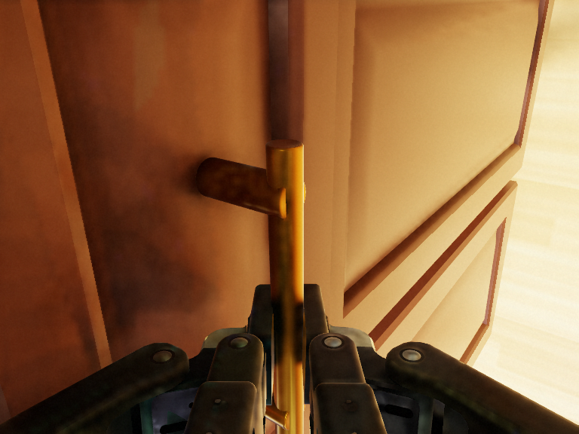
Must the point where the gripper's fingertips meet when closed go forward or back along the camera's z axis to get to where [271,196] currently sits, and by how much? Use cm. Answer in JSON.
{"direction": "back", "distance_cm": 3.9}

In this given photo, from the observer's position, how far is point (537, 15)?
1.929 ft

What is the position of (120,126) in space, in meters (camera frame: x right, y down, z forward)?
(-0.043, -0.023, 0.124)

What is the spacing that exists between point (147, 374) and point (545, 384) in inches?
40.48

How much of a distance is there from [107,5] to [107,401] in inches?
3.49

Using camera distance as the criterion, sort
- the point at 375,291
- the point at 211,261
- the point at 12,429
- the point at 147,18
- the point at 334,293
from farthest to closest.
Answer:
the point at 375,291 → the point at 334,293 → the point at 211,261 → the point at 147,18 → the point at 12,429

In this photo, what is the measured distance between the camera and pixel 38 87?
100mm

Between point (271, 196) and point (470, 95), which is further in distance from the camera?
point (470, 95)

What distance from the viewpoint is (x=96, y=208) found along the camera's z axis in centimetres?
12.8

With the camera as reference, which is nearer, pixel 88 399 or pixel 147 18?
pixel 88 399

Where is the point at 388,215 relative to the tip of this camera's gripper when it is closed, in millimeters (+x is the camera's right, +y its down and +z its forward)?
(70, -33, 173)

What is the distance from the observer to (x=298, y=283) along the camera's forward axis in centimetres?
14.2

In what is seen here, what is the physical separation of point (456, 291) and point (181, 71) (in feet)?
1.705

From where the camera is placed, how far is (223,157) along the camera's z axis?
153 millimetres

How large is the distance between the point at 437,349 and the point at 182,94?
0.094 meters

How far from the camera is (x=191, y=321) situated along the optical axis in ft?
0.523

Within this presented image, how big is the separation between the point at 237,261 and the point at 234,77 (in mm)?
63

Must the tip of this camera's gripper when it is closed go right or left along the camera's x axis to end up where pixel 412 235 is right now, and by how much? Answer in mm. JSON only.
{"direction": "right", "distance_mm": 103}

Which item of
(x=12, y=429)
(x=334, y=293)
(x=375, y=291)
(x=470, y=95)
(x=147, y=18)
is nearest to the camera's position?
(x=12, y=429)

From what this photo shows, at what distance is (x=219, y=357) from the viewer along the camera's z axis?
0.377 ft

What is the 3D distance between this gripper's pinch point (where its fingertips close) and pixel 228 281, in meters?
0.023

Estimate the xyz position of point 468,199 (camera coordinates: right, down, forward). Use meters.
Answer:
(0.186, -0.018, 0.504)

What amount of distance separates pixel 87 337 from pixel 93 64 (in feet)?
0.223

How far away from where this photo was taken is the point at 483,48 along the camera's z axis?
43.2cm

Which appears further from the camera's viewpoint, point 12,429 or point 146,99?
point 146,99

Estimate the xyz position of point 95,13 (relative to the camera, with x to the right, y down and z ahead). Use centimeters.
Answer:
(-4.5, -4.7, 11.2)

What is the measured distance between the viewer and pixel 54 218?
0.109 m
